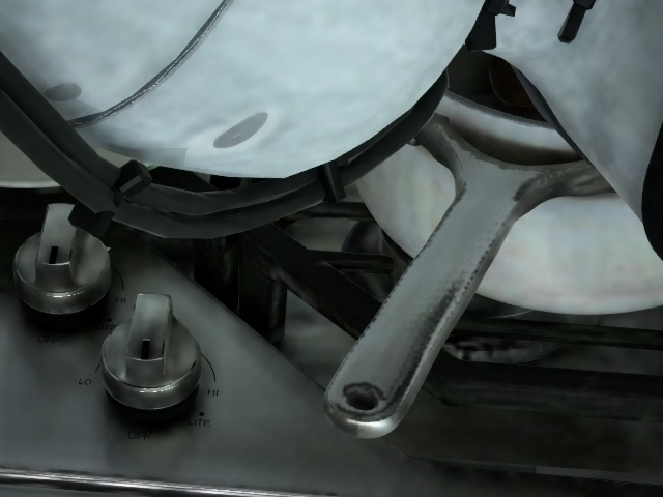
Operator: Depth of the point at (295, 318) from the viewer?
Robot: The point at (295, 318) sits about 90.3 cm away.
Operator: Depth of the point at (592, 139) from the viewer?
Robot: The point at (592, 139) sits about 58.0 cm away.
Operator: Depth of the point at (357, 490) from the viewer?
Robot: The point at (357, 490) sits about 79.2 cm away.
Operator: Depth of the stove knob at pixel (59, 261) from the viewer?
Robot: The stove knob at pixel (59, 261) sits about 82.5 cm away.
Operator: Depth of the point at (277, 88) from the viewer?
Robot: The point at (277, 88) sits about 36.1 cm away.
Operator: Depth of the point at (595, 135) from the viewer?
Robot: The point at (595, 135) sits about 57.7 cm away.
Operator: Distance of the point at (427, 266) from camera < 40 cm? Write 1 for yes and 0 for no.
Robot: 0
